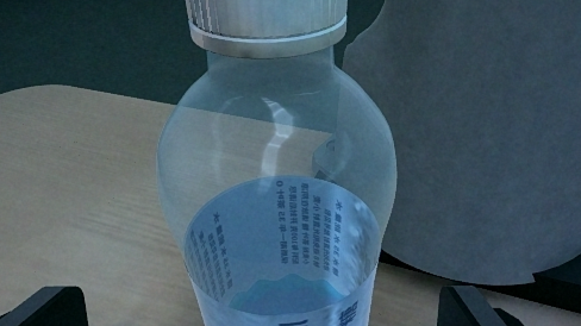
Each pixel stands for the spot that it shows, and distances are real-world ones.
The estimated distance from pixel (x=125, y=174) to pixel (x=310, y=50) is 10 inches.
The estimated distance from pixel (x=513, y=215) to the clear bottle located at (x=306, y=168) is 5 inches.
The estimated distance from pixel (x=520, y=37) to pixel (x=406, y=271) is 5 inches.
The estimated distance from pixel (x=424, y=46) to pixel (x=478, y=309) is 5 inches.
Along the camera's viewing axis, the clear bottle located at (x=306, y=168) is 3 inches out.
Pixel (x=424, y=46) has a depth from the camera of 7 inches.
Measured from the camera, pixel (x=406, y=271) is 9 inches away.
Of pixel (x=478, y=309) and pixel (x=125, y=174), the more distant from the viewpoint is pixel (x=125, y=174).
